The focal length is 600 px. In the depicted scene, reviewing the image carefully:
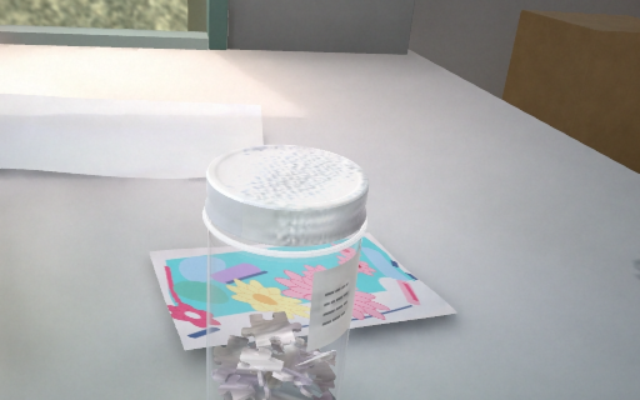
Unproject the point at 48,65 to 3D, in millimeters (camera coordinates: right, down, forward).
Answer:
(-352, -174, 774)

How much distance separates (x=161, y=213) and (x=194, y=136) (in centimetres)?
15.8

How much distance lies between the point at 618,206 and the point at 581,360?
23.8 cm

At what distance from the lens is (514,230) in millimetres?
452

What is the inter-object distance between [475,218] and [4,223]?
13.33 inches

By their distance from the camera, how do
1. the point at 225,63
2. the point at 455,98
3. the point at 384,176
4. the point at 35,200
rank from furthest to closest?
the point at 225,63 > the point at 455,98 > the point at 384,176 > the point at 35,200

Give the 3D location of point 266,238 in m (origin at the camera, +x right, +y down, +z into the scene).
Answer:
(-0.016, 0.011, 0.177)

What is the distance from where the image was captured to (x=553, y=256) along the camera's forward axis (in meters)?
0.419

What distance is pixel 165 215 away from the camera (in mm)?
427

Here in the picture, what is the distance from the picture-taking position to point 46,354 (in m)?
0.288

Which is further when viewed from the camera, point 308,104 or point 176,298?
point 308,104

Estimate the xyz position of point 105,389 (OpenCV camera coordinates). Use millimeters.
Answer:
(-97, 86, 270)

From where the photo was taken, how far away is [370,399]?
279 millimetres

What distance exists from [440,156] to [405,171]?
0.062m

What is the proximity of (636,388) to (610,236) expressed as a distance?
0.589 ft

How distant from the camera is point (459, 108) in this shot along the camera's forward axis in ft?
2.476

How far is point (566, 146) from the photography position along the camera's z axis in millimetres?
648

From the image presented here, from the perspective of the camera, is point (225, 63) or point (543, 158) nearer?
point (543, 158)

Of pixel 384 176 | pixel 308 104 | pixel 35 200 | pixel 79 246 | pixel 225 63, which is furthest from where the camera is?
pixel 225 63

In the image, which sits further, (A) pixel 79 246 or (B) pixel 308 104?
(B) pixel 308 104

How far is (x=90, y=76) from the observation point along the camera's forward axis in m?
0.743

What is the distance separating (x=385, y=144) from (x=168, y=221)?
265mm

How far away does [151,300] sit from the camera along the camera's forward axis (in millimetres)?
334
